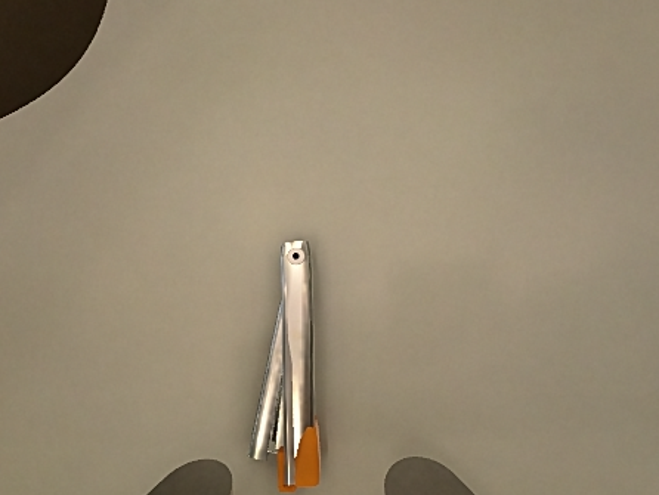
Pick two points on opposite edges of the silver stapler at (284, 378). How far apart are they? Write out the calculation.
True size ≈ 9.7 cm
Endpoints: (284, 243), (284, 491)
Size in the image = 491 - 243 = 248 px
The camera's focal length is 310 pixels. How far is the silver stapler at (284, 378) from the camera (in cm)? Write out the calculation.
Depth = focal length * true size / size in the image = 310 * 9.7 / 248 = 12.1 cm
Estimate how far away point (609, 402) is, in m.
0.140
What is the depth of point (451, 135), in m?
0.153
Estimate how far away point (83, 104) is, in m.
0.155
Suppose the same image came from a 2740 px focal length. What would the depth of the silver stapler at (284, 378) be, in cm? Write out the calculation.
Depth = focal length * true size / size in the image = 2740 * 9.7 / 248 = 107.2 cm
